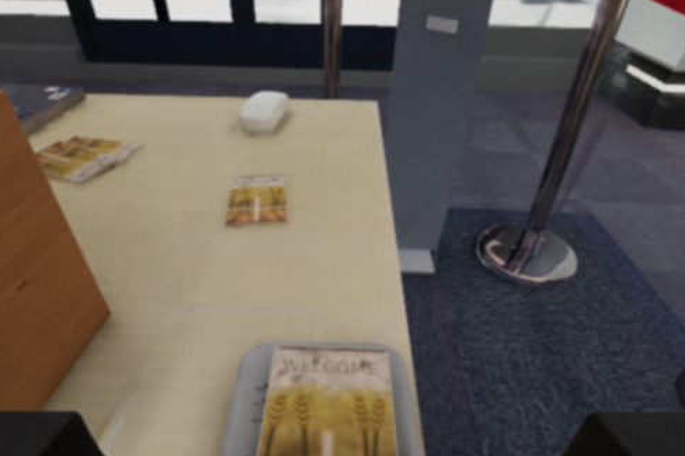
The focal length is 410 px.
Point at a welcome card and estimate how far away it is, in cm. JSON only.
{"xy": [246, 198], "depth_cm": 37.7}
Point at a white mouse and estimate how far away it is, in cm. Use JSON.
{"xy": [260, 105], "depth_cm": 49.0}
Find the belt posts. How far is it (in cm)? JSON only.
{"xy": [510, 256], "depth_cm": 147.5}
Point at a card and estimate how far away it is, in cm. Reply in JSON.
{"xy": [61, 157], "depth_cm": 42.8}
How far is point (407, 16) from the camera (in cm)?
104.4
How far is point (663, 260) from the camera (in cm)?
152.6
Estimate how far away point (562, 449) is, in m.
0.966
